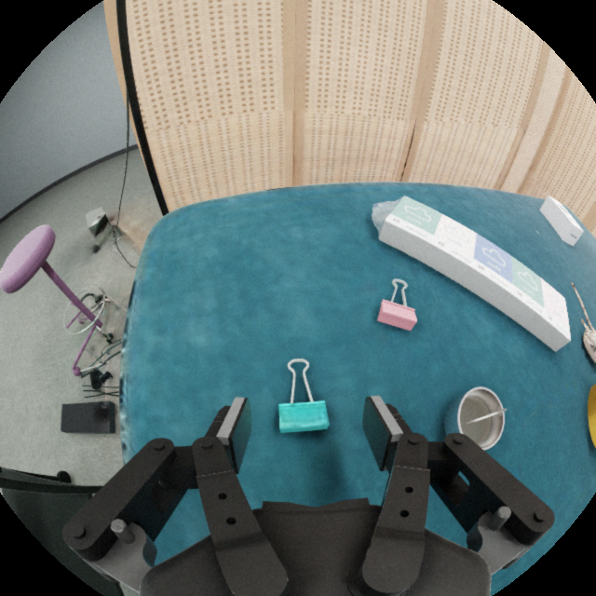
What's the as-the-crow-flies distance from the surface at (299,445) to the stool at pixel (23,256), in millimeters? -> Approx. 973mm
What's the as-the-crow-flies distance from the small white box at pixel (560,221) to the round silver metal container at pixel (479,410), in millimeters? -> Approx. 618mm
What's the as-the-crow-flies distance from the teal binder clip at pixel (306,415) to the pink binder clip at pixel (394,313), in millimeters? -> Approx. 108mm
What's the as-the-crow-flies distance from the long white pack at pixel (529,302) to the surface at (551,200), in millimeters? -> Approx. 520mm
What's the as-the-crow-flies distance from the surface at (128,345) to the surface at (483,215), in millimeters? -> Approx. 543mm
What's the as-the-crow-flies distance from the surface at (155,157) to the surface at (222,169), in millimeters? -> Approx. 223mm
